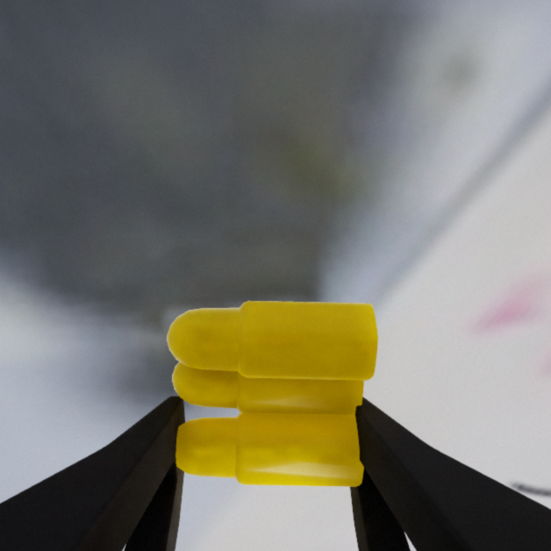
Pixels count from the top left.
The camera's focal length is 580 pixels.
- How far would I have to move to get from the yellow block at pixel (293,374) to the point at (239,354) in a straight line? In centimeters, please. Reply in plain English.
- The distance separating the yellow block at pixel (293,374) and the point at (239,354) is roughly 1.1 centimeters.
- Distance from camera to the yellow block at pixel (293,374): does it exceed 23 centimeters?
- Nope.
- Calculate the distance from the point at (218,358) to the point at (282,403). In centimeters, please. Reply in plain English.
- The estimated distance from the point at (282,403) to the point at (218,358) is 1.8 centimeters.
